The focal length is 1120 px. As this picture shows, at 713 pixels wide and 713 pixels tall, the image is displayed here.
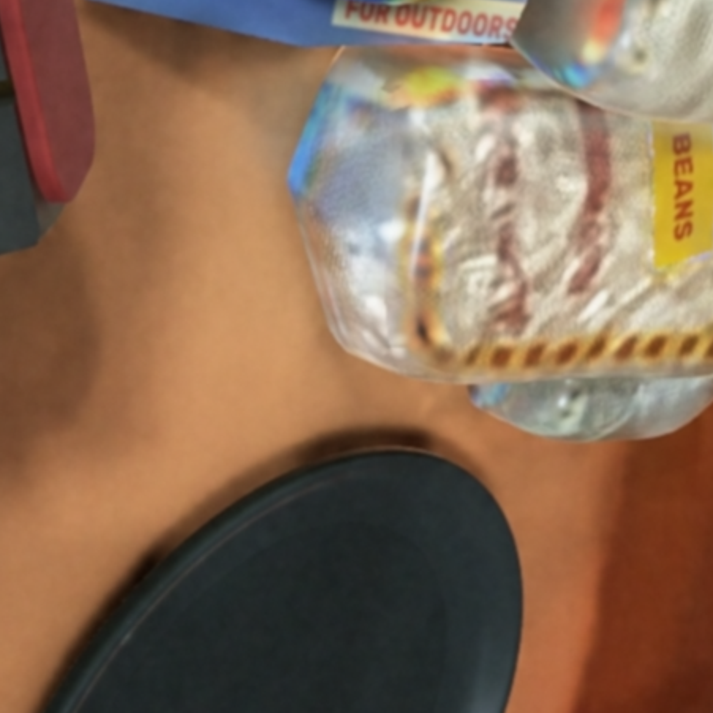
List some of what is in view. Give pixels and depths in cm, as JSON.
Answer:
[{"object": "black round tray", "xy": [392, 648], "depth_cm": 47.7}]

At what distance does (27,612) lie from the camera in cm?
34.5

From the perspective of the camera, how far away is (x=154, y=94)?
321 millimetres

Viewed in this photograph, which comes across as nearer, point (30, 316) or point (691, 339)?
point (30, 316)

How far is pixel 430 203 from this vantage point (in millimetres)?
329

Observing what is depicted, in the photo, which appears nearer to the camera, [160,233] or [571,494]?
[160,233]

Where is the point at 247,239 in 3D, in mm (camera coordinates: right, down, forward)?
(-35, -37, 360)

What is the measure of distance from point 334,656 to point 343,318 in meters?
0.161

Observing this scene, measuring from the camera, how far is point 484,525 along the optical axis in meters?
0.476

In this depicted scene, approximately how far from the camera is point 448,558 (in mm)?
484

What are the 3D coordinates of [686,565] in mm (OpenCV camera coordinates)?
(204, 129, 678)

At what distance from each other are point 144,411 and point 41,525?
0.148ft

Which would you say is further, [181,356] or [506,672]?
[506,672]

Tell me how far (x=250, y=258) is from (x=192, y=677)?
15.0 cm

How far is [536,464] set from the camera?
521 mm

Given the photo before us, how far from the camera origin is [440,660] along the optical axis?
1.661ft

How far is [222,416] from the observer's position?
375 millimetres

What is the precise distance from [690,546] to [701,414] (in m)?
0.094
